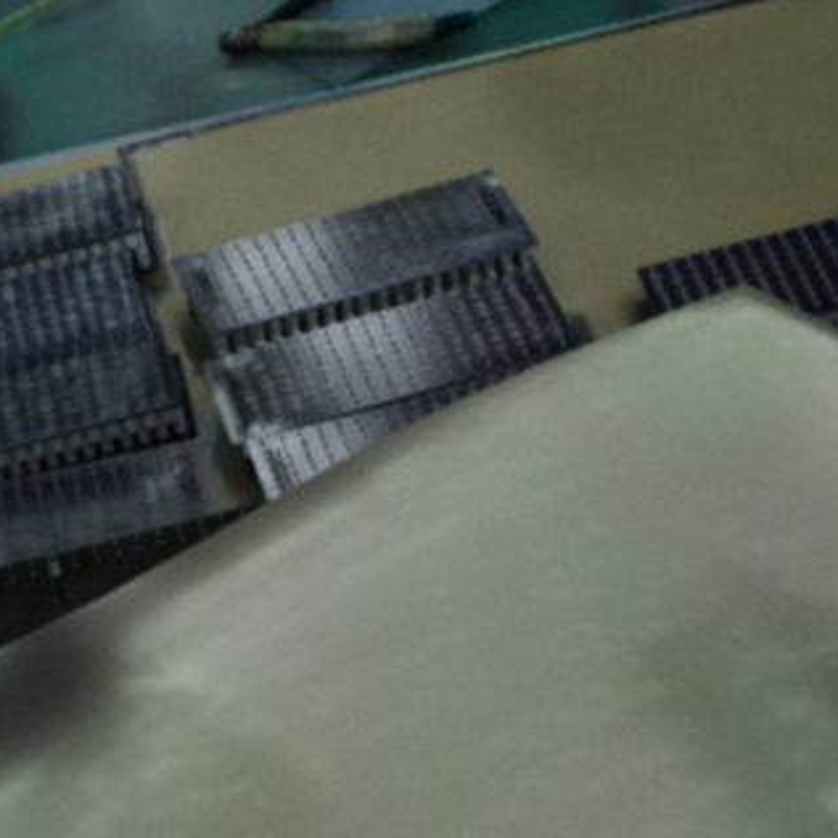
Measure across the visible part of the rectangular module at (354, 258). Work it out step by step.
Actual size: about 13.5 cm
Edge pixels: (190, 305), (520, 211)
Size in the image = sqrt((520 - 190)^2 + (305 - 211)^2) = 343 px
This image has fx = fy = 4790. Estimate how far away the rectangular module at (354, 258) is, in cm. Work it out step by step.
Depth = focal length * actual size / size in the image = 4790 * 13.5 / 343 = 188.5 cm
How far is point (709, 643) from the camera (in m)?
1.440
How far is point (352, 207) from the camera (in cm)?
196.8
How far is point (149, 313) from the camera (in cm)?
191.8
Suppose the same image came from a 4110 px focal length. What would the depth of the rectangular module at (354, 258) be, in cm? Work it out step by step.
Depth = focal length * actual size / size in the image = 4110 * 13.5 / 343 = 161.8 cm
